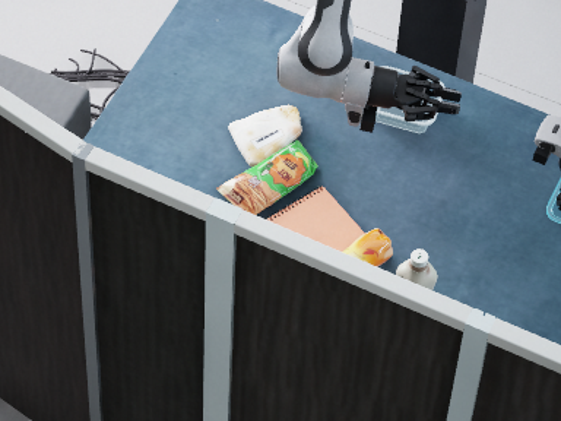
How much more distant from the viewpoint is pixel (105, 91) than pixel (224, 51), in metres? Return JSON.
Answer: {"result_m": 0.83}
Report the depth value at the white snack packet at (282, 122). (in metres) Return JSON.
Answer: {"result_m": 4.52}
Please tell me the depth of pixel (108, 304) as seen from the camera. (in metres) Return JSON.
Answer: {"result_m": 4.33}
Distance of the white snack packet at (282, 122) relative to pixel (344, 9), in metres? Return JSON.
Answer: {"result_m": 0.40}
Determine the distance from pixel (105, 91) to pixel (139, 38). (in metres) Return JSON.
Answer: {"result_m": 0.18}
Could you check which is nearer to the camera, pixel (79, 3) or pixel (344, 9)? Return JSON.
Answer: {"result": "pixel (344, 9)"}
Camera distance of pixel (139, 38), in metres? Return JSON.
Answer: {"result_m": 5.56}
